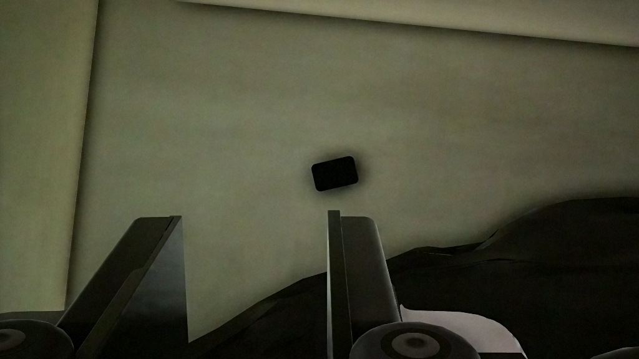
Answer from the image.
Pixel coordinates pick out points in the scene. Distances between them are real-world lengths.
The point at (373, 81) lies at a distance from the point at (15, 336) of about 140 millimeters.
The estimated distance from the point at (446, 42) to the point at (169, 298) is 117 millimeters.
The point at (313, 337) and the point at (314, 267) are 40 millimeters apart.
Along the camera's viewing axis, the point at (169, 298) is 97 millimeters out.
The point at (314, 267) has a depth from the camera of 194 millimeters.
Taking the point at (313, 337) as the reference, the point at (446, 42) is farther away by 31 millimeters.
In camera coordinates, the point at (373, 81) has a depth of 190 millimeters.
